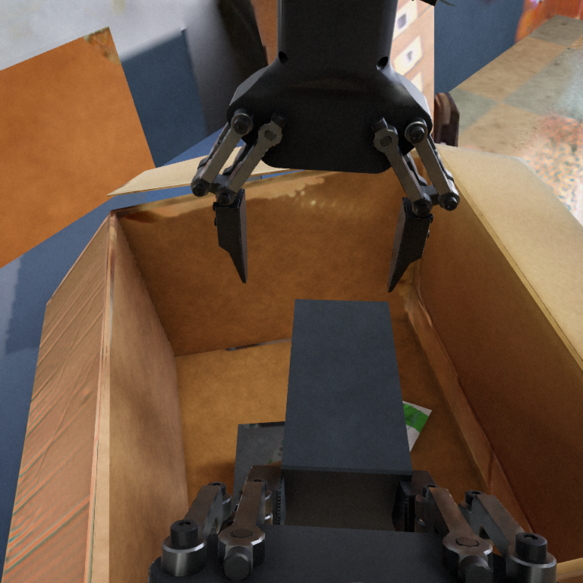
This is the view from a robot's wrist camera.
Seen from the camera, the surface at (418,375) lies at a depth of 664 millimeters.
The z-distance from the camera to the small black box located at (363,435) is 188 millimeters.
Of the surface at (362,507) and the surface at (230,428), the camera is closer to the surface at (362,507).
